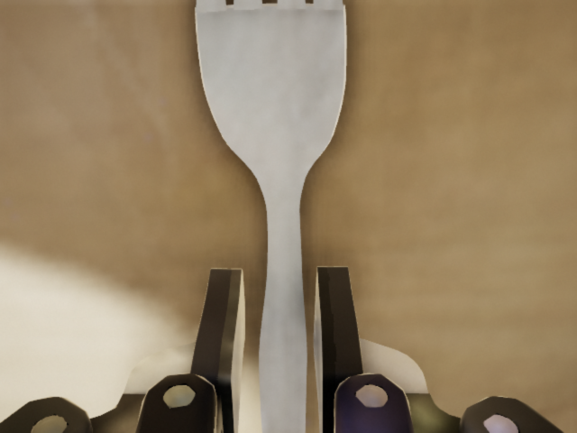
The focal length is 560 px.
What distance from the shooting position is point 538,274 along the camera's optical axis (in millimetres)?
151

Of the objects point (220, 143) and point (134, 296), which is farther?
point (134, 296)

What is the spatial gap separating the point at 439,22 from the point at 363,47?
0.65 inches

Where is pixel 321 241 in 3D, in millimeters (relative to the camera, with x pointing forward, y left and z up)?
(145, -8, -6)

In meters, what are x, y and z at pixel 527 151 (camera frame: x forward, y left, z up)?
(0.134, -0.057, 0.016)

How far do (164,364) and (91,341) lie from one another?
6.4 centimetres

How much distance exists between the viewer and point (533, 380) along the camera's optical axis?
170 mm

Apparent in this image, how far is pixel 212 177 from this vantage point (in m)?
0.135

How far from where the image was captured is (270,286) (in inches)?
5.22

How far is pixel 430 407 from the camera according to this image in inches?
3.80

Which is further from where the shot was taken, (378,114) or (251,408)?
(251,408)

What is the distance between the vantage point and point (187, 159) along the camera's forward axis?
0.133 meters

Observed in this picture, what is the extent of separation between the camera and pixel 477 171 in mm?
136

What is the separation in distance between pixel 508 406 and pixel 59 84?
10.9cm

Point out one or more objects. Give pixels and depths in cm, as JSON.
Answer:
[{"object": "white plastic fork", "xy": [264, 102], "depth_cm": 11.4}]

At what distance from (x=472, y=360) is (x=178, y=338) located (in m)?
0.086

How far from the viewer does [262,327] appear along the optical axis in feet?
0.456

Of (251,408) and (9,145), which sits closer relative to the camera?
(9,145)
